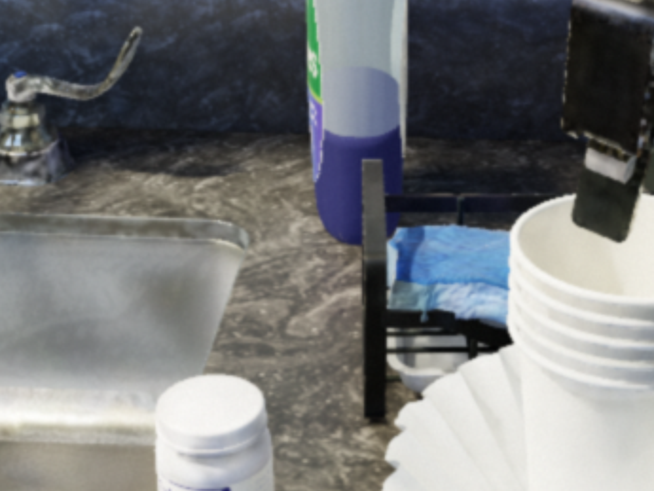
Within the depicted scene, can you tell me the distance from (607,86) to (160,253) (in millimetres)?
507

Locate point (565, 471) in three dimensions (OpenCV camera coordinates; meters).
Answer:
(0.092, 0.087, 0.560)

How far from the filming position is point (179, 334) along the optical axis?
3.090 feet

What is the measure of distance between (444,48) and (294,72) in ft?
0.337

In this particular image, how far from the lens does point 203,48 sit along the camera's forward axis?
99.5 centimetres

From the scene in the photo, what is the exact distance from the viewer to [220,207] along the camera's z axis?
3.005ft

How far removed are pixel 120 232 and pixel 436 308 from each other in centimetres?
30.1

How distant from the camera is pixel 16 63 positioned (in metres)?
1.017

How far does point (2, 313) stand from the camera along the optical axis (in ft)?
3.120

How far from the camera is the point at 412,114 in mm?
999

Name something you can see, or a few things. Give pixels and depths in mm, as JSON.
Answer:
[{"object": "black wire sponge rack", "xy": [404, 327], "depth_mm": 674}]

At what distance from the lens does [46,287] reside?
938 millimetres

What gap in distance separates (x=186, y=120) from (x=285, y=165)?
93 millimetres

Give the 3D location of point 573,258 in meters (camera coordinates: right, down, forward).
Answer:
(0.099, 0.005, 0.588)

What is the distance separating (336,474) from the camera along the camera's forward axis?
0.667 m
